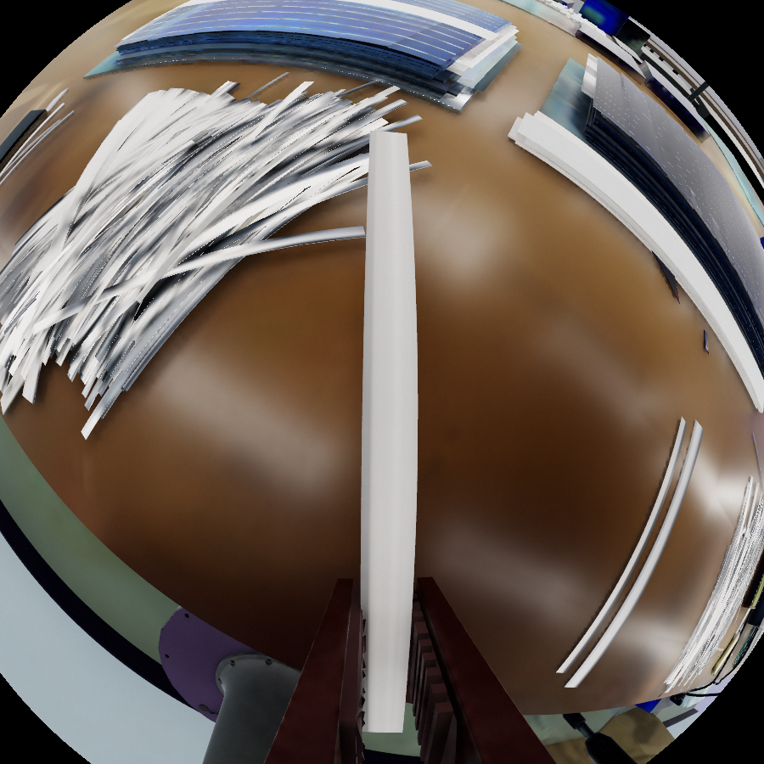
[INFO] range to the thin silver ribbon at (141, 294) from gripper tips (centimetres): 13
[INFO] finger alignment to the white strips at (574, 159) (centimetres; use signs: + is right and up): (+11, +19)
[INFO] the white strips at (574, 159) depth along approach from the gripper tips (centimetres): 3
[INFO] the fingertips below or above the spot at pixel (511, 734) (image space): above
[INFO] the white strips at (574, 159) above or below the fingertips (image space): above
